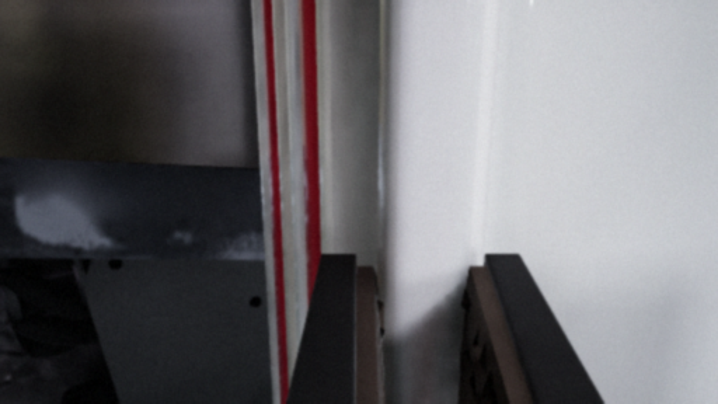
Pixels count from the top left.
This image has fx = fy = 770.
- Tell me which of the spot at (442, 219) and the spot at (554, 156) sits nearer to the lens.
- That's the spot at (442, 219).
- Which is nearer to us in this shot, the spot at (100, 326) or the spot at (550, 147)?
- The spot at (550, 147) is closer.
- How long would a straight line from the spot at (550, 147) to the spot at (100, 326) be? [millimeters]
- That's roughly 678 mm.
- What's the z-distance of the spot at (391, 84) from the camera? [millimeters]
- About 76 mm from the camera.
- 200 mm — is the spot at (326, 263) closer than that to the camera? (yes/no)
- Yes
- Please estimate how far the spot at (396, 59) lies from the spot at (391, 84). [millimeters]
- About 3 mm apart.
